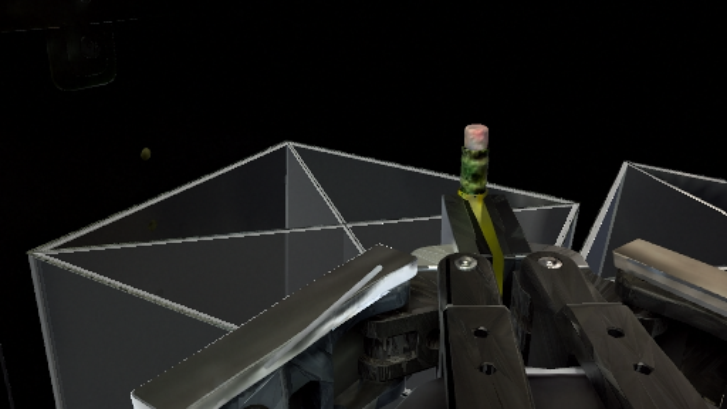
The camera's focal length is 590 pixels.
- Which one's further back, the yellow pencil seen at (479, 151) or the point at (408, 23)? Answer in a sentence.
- My answer is the point at (408, 23).
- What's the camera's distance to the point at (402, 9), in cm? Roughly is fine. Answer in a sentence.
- The depth is 41 cm.
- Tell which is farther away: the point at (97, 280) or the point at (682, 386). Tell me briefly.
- The point at (97, 280), by depth.
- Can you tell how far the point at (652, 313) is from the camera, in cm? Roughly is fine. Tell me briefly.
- 12 cm.
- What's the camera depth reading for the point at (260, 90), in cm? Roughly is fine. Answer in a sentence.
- Its depth is about 29 cm.
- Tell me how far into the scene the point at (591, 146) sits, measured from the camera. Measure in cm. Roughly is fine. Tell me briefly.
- Maybe 63 cm.
